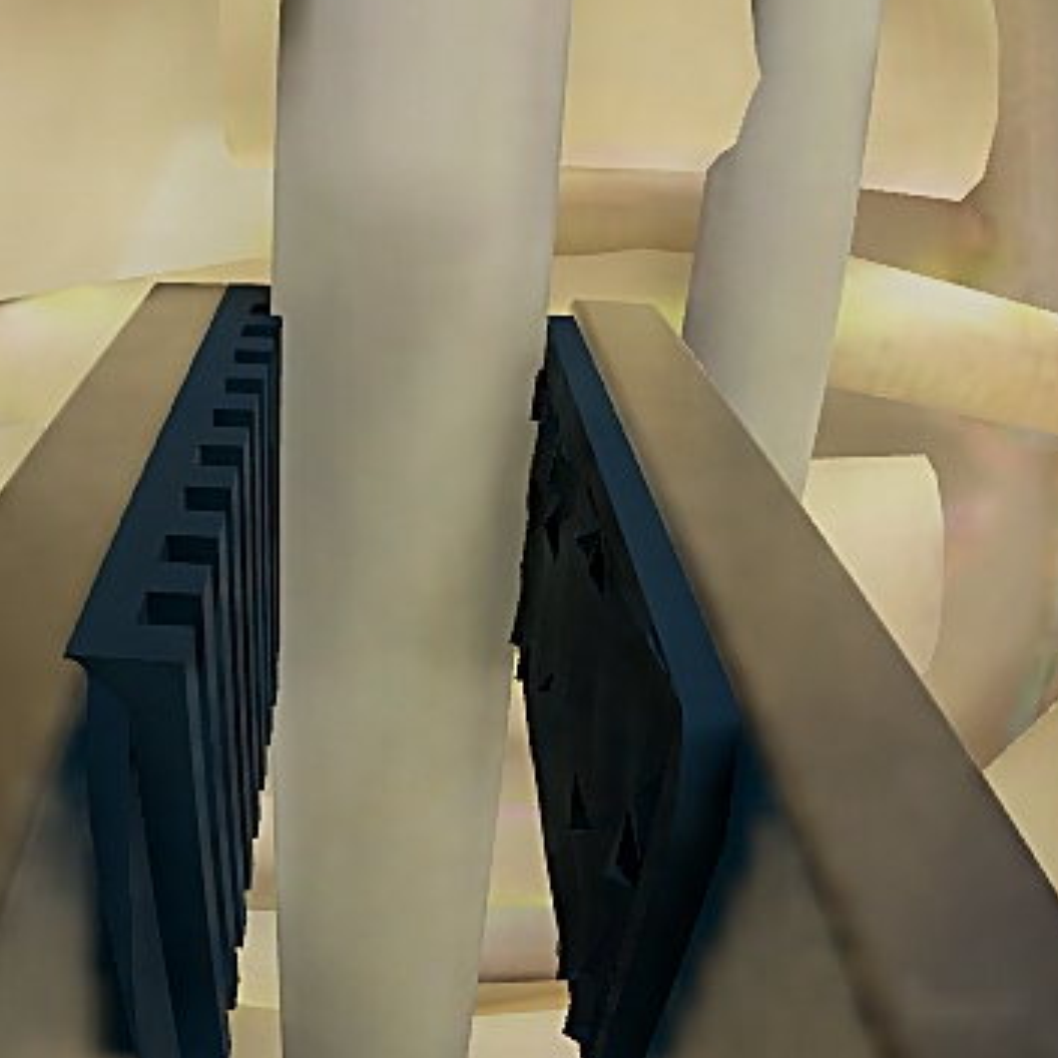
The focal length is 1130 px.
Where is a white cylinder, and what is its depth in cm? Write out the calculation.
Location: (365, 133)
Opposite edges: (271, 268), (549, 285)
Size in pixels = √((549 − 271)² + (285 − 268)²) = 279 px
True size ≈ 1.6 cm
Depth = focal length × true size / size in pixels = 1130 × 1.6 / 279 = 6.5 cm
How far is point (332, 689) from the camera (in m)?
0.07
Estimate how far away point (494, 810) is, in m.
0.08
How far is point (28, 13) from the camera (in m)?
0.13
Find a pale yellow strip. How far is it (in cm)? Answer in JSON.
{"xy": [906, 341], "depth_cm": 11.6}
